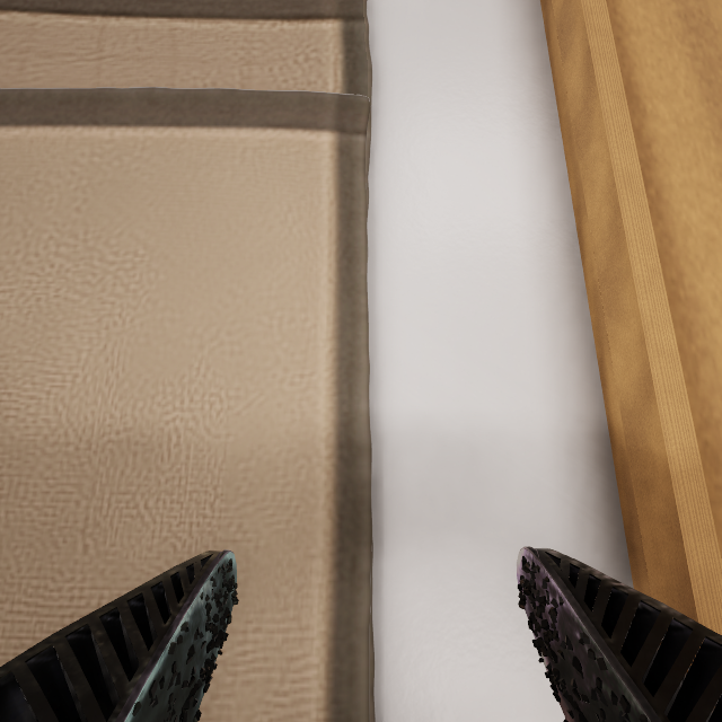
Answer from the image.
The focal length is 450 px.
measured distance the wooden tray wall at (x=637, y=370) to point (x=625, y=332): 0.5 inches
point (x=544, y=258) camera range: 6.0 inches
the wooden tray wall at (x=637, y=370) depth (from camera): 4.8 inches
